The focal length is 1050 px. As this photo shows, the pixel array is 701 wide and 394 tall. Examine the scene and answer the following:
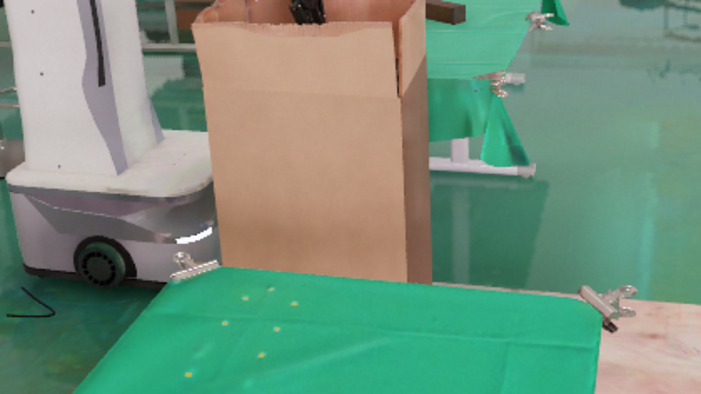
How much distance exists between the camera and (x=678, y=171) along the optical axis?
342.1 centimetres

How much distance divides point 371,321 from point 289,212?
778mm

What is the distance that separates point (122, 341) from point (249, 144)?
0.790 m

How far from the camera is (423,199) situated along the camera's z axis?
225.0 centimetres

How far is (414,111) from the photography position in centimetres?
209.8

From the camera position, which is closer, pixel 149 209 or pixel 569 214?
pixel 149 209

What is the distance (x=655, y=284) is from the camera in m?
2.753

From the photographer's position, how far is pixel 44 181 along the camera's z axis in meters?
2.758

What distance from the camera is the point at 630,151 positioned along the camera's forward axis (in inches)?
141.66

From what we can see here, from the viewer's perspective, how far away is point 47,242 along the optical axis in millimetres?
2829

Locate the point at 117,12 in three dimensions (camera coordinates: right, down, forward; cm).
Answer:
(-60.4, -47.8, 271.7)

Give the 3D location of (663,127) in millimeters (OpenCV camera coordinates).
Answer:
(1117, -247, 3784)

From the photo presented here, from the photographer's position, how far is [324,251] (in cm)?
214.1

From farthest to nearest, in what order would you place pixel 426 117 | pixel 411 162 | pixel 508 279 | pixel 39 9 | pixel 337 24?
pixel 508 279, pixel 39 9, pixel 426 117, pixel 411 162, pixel 337 24

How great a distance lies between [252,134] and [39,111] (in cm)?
92.4

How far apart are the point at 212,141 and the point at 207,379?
0.912 meters

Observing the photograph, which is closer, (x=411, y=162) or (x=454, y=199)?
(x=411, y=162)

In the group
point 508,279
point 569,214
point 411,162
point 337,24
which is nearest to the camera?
point 337,24

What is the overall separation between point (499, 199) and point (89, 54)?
134.6cm

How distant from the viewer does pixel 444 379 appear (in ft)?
4.089

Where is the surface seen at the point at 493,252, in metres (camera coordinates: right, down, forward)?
(0.399, 0.156, 2.961)

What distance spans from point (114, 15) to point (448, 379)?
1764mm

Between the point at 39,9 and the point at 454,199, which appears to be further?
the point at 454,199
